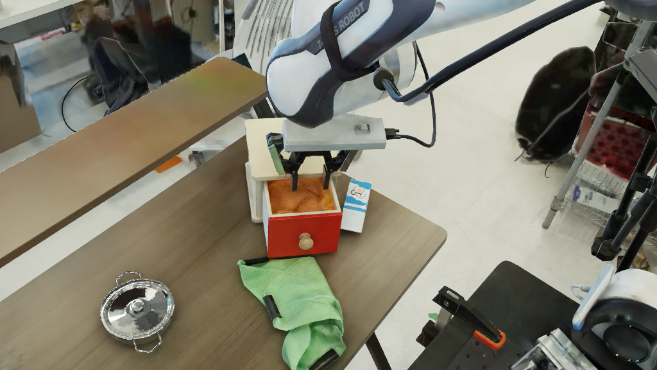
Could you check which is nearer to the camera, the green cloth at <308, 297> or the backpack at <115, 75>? green cloth
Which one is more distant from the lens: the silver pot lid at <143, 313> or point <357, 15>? silver pot lid at <143, 313>
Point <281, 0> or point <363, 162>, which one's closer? point <281, 0>
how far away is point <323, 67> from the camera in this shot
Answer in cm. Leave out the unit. 57.1
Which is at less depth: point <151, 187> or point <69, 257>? point <69, 257>
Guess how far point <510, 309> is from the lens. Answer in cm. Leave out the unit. 85.1
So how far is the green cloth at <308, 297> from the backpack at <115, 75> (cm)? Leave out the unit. 161.0
